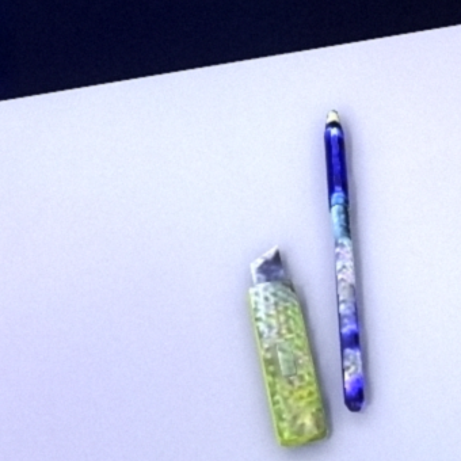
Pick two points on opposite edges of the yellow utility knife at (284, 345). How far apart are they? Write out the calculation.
Real span ≈ 2.0 cm
Edge pixels: (259, 351), (307, 341)
Span in the image = sqrt((307 - 259)^2 + (351 - 341)^2) = 49 px
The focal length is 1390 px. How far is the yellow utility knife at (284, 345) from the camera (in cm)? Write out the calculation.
Depth = focal length * real span / span in the image = 1390 * 2.0 / 49 = 56.7 cm
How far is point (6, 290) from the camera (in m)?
0.604
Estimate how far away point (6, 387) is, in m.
0.576
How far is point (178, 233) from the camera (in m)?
0.617
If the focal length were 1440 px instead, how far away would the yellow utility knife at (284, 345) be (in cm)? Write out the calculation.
Depth = focal length * real span / span in the image = 1440 * 2.0 / 49 = 58.8 cm
